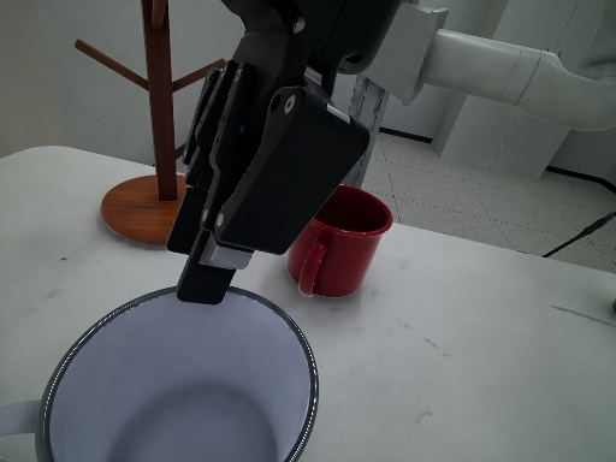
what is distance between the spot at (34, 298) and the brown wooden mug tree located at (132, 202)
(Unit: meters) around 0.141m
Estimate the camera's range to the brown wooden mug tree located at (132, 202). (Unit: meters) around 0.373m
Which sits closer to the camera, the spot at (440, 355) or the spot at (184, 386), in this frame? the spot at (184, 386)
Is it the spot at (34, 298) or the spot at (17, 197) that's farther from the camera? the spot at (17, 197)
